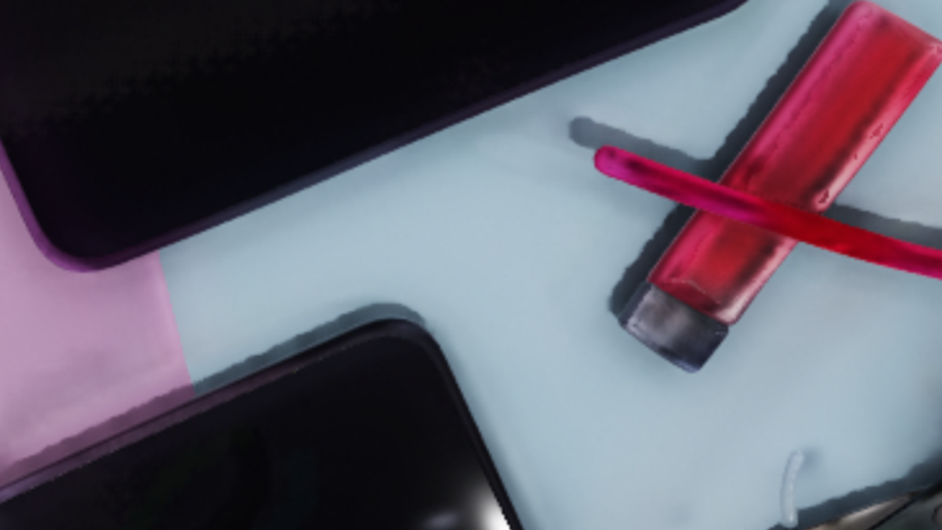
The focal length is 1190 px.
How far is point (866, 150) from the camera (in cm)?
25.5
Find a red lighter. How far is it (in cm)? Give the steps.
Position in the image: (812, 145)
Opposite edges: (790, 83), (877, 147)
Span in the image = √((877 - 790)² + (147 - 83)²) = 108 px
Real span ≈ 2.3 cm
Distance from the camera = focal length × real span / span in the image = 1190 × 2.3 / 108 = 25.3 cm
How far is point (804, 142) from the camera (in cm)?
25.4
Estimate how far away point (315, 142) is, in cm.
25.3
